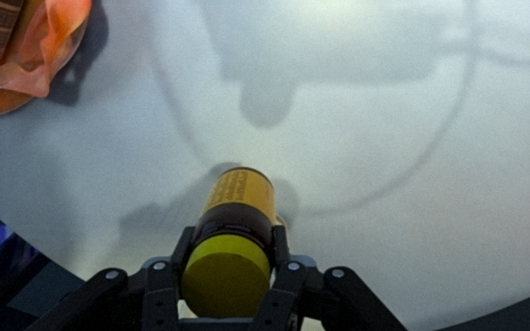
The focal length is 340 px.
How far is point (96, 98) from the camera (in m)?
0.34
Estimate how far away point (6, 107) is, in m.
0.32
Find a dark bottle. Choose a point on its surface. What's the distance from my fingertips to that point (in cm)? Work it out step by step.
Where the fingertips would meet: at (236, 239), depth ≈ 19.8 cm
Dark bottle: at (231, 194), depth ≈ 19.5 cm
Ahead = object depth - fingertip depth = 19.5 - 19.8 = -0.3 cm
Right of the fingertips ≈ -0.2 cm
Down from the fingertips ≈ -2.6 cm
Straight-line distance = √(ahead² + right² + down²) = √((-0.3)² + (-0.2)² + (-2.6)²) = 2.6 cm
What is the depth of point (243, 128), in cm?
34.4
